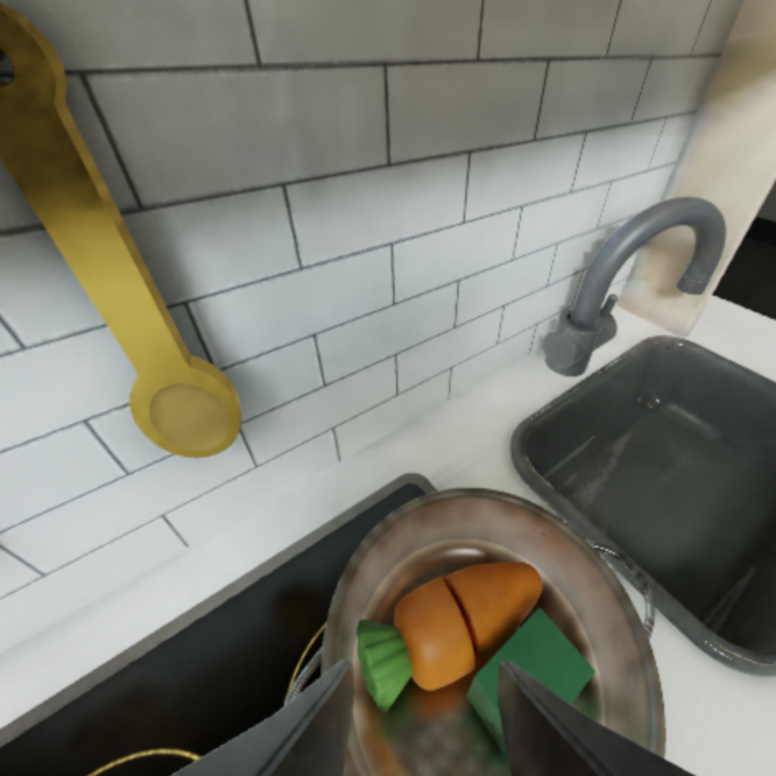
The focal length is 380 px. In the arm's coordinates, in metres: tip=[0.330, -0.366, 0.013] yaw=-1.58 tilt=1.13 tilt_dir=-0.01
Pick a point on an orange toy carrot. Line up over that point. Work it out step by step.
Orange toy carrot: pixel (428, 628)
Where the gripper would land: (421, 732)
Offset right in the image ≈ 0.003 m
Offset up in the image ≈ 0.026 m
Image right, in the arm's axes = (cos(yaw), sin(yaw)) = (cos(-1.58), sin(-1.58)) = (-0.009, -1.000)
Image up, in the arm's axes = (-sin(yaw), cos(yaw)) = (1.000, -0.009)
Move = offset right × image right + offset up × image up = 0.003 × (-0.009, -1.000) + 0.026 × (1.000, -0.009) = (0.026, -0.003) m
Target = tip + move = (0.330, -0.366) + (0.026, -0.003) = (0.356, -0.369) m
Distance to move = √(0.026² + (-0.003)²) = 0.026 m
Lined up already (within 0.02 m)? 0.026 ≥ 0.02, so no
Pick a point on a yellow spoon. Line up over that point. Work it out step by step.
Yellow spoon: pixel (176, 388)
Where the gripper would land: (421, 732)
Offset right in the image ≈ -0.093 m
Offset up in the image ≈ 0.080 m
Image right, in the arm's axes = (cos(yaw), sin(yaw)) = (cos(-1.58), sin(-1.58)) = (-0.009, -1.000)
Image up, in the arm's axes = (-sin(yaw), cos(yaw)) = (1.000, -0.009)
Move = offset right × image right + offset up × image up = -0.093 × (-0.009, -1.000) + 0.080 × (1.000, -0.009) = (0.081, 0.092) m
Target = tip + move = (0.330, -0.366) + (0.081, 0.092) = (0.411, -0.274) m
Distance to move = √(0.081² + 0.092²) = 0.123 m
Lined up already (within 0.02 m)? 0.123 ≥ 0.02, so no
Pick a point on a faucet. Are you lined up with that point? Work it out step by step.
Faucet: pixel (571, 352)
Where the gripper would land: (421, 732)
Offset right in the image ≈ 0.123 m
Offset up in the image ≈ 0.218 m
Image right, in the arm's axes = (cos(yaw), sin(yaw)) = (cos(-1.58), sin(-1.58)) = (-0.009, -1.000)
Image up, in the arm's axes = (-sin(yaw), cos(yaw)) = (1.000, -0.009)
Move = offset right × image right + offset up × image up = 0.123 × (-0.009, -1.000) + 0.218 × (1.000, -0.009) = (0.217, -0.125) m
Target = tip + move = (0.330, -0.366) + (0.217, -0.125) = (0.547, -0.491) m
Distance to move = √(0.217² + (-0.125)²) = 0.250 m
Lined up (within 0.02 m)? 0.250 ≥ 0.02, so no
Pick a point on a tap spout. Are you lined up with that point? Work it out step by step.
Tap spout: pixel (655, 224)
Where the gripper would land: (421, 732)
Offset right in the image ≈ 0.162 m
Offset up in the image ≈ 0.238 m
Image right, in the arm's axes = (cos(yaw), sin(yaw)) = (cos(-1.58), sin(-1.58)) = (-0.009, -1.000)
Image up, in the arm's axes = (-sin(yaw), cos(yaw)) = (1.000, -0.009)
Move = offset right × image right + offset up × image up = 0.162 × (-0.009, -1.000) + 0.238 × (1.000, -0.009) = (0.237, -0.164) m
Target = tip + move = (0.330, -0.366) + (0.237, -0.164) = (0.567, -0.530) m
Distance to move = √(0.237² + (-0.164)²) = 0.288 m
Lined up (within 0.02 m)? 0.288 ≥ 0.02, so no
